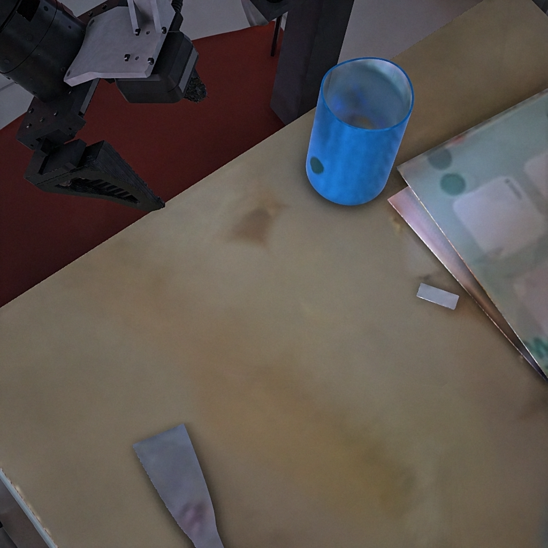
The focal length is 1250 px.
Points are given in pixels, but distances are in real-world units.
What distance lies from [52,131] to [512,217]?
1.257 ft

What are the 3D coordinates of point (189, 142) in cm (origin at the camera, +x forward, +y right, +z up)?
(134.8, -9.1, 14.3)

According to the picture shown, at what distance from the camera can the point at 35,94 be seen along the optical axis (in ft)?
2.61

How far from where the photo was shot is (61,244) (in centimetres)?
128.0

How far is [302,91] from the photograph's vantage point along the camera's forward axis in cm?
126.8

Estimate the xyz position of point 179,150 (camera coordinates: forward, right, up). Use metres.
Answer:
(1.343, -0.102, 0.134)

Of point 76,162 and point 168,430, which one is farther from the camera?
point 168,430

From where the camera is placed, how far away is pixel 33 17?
0.76 metres

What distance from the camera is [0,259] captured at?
126.4 centimetres

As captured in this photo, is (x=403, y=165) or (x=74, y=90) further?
(x=403, y=165)

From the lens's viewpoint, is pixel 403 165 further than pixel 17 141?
No

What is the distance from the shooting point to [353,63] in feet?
3.00

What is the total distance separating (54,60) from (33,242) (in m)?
0.52

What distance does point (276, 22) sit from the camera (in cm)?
134.5

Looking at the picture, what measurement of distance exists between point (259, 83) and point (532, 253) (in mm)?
509

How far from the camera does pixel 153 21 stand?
755mm

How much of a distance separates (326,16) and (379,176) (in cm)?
27.2
